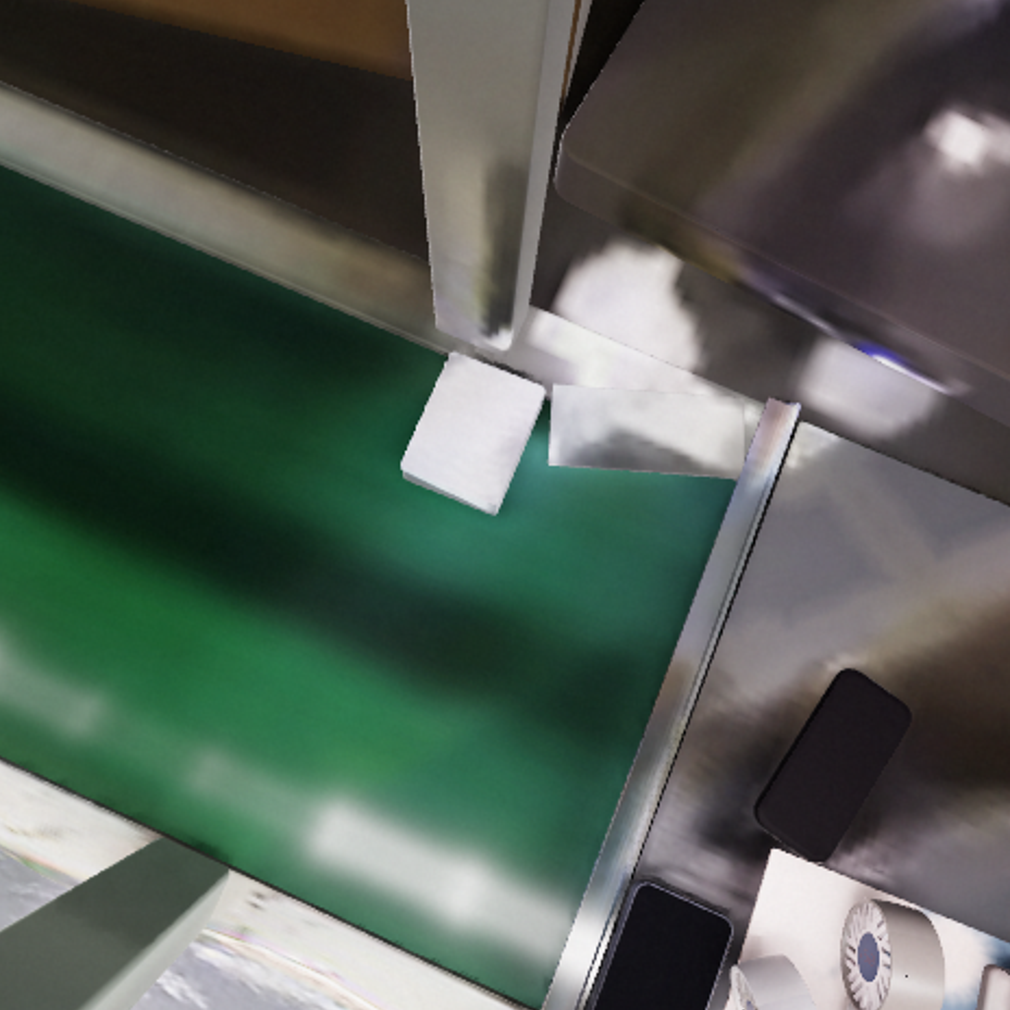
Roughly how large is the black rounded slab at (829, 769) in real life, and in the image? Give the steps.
Physical span ≈ 12.5 cm
Endpoints: (783, 843), (882, 687)
Span in the image = sqrt((882 - 783)^2 + (843 - 687)^2) = 185 px
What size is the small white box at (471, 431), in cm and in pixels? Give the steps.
Physical span ≈ 9.8 cm
Endpoints: (445, 495), (498, 370)
Span in the image = sqrt((498 - 445)^2 + (495 - 370)^2) = 136 px
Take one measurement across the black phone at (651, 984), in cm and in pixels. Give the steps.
Physical span ≈ 7.0 cm
Endpoints: (603, 967), (709, 1005)
Span in the image = sqrt((709 - 603)^2 + (1005 - 967)^2) = 113 px
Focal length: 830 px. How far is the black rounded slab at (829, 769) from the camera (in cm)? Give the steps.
Depth = focal length * physical span / span in the image = 830 * 12.5 / 185 = 56.1 cm
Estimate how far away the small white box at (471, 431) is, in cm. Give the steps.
Depth = focal length * physical span / span in the image = 830 * 9.8 / 136 = 59.8 cm
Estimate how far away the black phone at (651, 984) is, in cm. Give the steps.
Depth = focal length * physical span / span in the image = 830 * 7.0 / 113 = 51.4 cm
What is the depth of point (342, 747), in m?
0.577
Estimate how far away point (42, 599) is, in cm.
59.4
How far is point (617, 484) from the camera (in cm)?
62.1
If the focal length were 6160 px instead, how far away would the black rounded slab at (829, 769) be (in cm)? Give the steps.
Depth = focal length * physical span / span in the image = 6160 * 12.5 / 185 = 416.2 cm
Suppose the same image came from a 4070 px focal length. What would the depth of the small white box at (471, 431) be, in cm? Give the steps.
Depth = focal length * physical span / span in the image = 4070 * 9.8 / 136 = 293.3 cm
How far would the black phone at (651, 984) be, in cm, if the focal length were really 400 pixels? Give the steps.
Depth = focal length * physical span / span in the image = 400 * 7.0 / 113 = 24.8 cm
